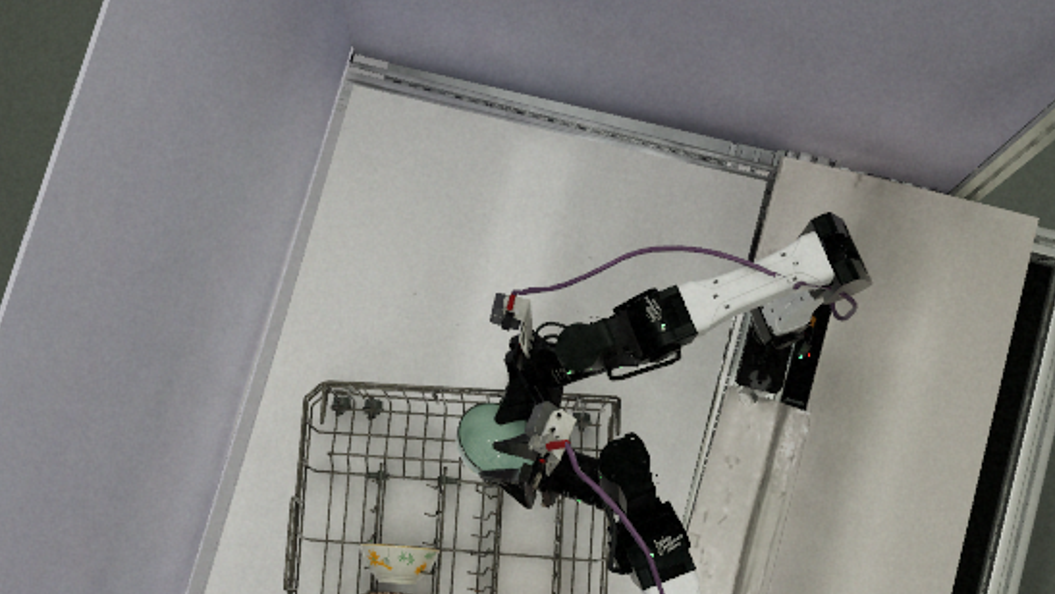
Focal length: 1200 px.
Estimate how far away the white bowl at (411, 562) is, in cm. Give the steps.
Actual size ~ 9.4 cm
Opposite edges: (366, 562), (429, 566)
Apparent size = sqrt((429 - 366)**2 + (566 - 562)**2) = 63 px
Depth = focal length * actual size / apparent size = 1200 * 9.4 / 63 = 179.0 cm
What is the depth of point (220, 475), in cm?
196.0
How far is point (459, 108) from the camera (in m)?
2.028
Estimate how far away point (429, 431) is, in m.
1.935
